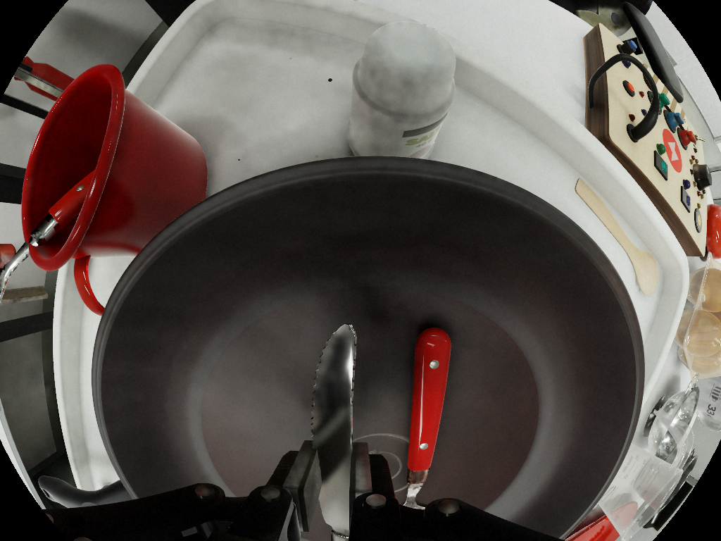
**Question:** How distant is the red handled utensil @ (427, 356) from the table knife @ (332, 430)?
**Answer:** 57 millimeters

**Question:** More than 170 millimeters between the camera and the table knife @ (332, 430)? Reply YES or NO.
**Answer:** NO

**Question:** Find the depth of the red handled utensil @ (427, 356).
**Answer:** 122 millimeters

